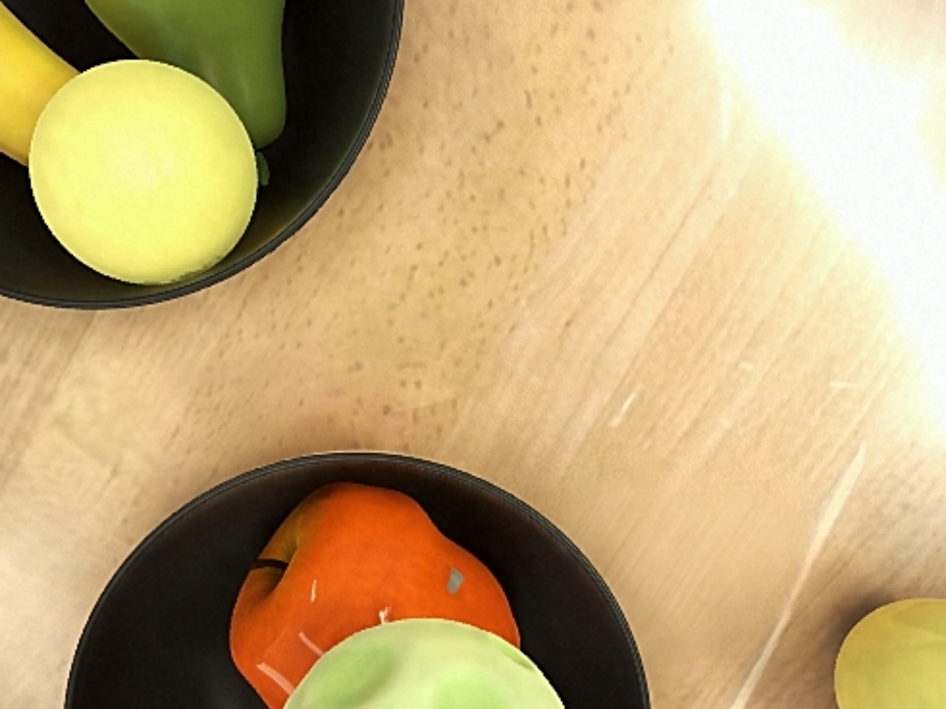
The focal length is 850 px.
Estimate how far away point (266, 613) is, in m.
0.24
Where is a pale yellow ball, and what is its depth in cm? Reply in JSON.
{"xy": [162, 182], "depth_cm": 20.8}
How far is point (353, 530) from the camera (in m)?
0.24
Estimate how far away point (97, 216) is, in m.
0.21
